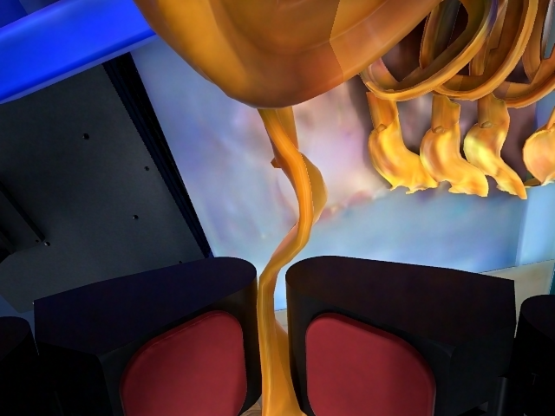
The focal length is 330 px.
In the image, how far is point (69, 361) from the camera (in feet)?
0.22

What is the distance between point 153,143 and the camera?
685 millimetres

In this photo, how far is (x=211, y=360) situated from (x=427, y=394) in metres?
0.05

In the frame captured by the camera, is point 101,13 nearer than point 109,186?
Yes

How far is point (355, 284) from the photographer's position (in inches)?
3.36

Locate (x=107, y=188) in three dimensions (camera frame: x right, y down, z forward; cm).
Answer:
(-34.8, -4.0, 68.7)

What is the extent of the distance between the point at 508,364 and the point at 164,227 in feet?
2.40

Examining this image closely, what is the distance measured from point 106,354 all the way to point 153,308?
15mm

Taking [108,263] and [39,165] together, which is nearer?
[39,165]

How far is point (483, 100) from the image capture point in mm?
242

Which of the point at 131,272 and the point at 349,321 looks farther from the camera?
the point at 131,272

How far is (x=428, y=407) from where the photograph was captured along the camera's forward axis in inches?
2.56

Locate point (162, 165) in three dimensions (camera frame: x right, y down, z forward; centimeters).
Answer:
(-24.1, -8.8, 70.2)

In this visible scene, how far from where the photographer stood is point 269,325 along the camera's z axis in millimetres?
79

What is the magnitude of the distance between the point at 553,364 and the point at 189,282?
0.262ft

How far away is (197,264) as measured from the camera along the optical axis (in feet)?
0.33

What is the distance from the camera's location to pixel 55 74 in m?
0.15
